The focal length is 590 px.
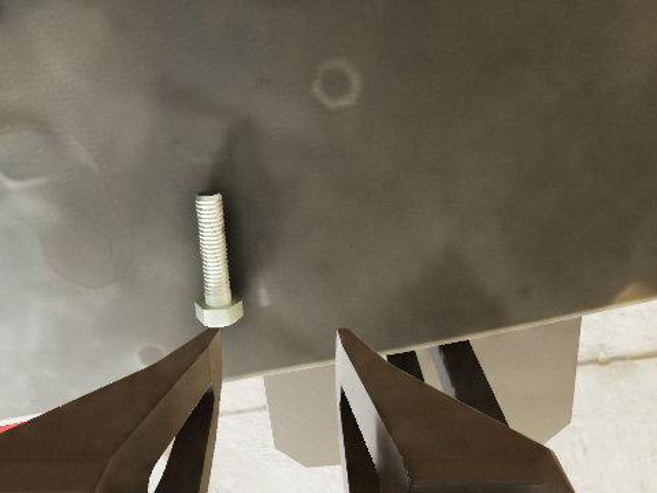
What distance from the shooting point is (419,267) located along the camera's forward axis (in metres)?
0.202

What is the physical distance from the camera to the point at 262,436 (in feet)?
4.980

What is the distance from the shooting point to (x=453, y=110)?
18.0 cm

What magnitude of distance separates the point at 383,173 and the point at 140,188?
0.077m

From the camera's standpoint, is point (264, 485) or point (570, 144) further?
point (264, 485)

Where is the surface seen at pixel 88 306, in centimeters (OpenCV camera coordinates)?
(-8.4, 2.1, 20.2)

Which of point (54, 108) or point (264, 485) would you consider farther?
point (264, 485)

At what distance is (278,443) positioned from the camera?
120.9 centimetres

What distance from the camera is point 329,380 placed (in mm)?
1149

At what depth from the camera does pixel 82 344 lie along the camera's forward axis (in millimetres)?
208

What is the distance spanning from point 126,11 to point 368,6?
68 mm

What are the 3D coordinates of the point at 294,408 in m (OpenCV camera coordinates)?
(-0.067, 0.322, 1.174)

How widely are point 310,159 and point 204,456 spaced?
3.77 inches

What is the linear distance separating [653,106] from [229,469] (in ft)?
5.110

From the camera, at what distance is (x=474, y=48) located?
17.3cm

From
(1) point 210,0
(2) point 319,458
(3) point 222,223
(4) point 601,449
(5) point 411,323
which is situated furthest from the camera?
(4) point 601,449

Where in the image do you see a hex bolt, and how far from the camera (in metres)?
[210,223], 0.182 metres

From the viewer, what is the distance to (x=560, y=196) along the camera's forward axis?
0.634 feet
